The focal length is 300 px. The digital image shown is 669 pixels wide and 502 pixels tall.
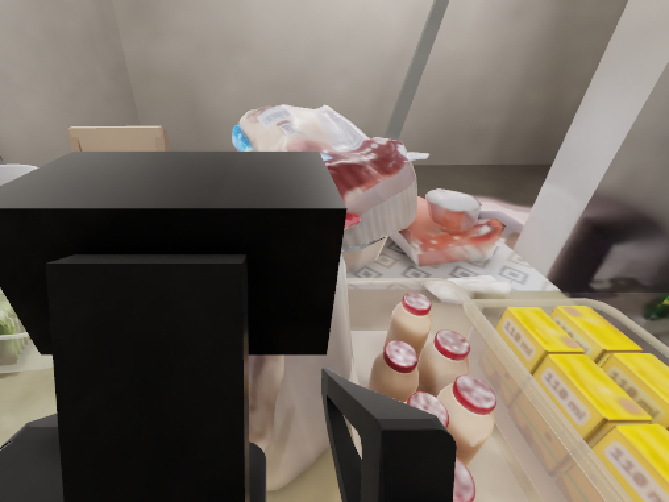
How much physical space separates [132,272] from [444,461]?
0.319 ft

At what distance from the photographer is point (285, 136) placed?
34.7 centimetres

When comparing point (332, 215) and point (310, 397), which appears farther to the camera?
point (310, 397)

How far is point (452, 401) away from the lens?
25.0cm

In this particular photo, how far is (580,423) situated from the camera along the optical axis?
0.260 meters

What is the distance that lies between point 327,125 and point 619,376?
37.0 cm

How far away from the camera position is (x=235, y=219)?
30mm

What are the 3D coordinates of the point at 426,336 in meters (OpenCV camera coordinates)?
(0.081, 0.081, 0.325)

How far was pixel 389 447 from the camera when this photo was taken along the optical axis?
88 mm

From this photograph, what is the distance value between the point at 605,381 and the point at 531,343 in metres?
0.044

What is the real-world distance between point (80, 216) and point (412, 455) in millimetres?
97

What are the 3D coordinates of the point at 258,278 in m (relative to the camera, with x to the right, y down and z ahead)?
(-0.010, 0.003, 0.035)

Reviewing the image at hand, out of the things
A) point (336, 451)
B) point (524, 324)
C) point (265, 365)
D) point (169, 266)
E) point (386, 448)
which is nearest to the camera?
point (169, 266)

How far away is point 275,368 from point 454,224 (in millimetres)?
393

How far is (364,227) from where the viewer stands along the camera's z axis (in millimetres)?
400

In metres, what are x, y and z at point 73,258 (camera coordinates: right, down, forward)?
(-0.028, 0.001, 0.027)

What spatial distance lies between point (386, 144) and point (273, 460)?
338 millimetres

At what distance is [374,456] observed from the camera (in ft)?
0.303

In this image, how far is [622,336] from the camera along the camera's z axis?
310 millimetres

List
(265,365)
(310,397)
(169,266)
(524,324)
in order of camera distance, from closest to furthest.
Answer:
(169,266) → (265,365) → (310,397) → (524,324)

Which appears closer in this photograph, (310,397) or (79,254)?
(79,254)

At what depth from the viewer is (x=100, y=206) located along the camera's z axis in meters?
0.027

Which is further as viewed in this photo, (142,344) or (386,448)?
(386,448)
